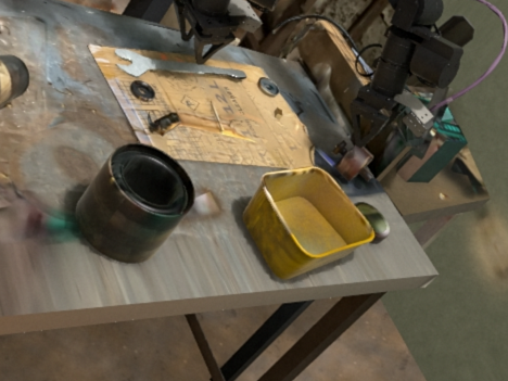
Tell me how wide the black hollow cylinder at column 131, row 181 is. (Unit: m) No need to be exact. 0.1
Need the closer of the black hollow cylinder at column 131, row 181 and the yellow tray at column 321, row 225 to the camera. black hollow cylinder
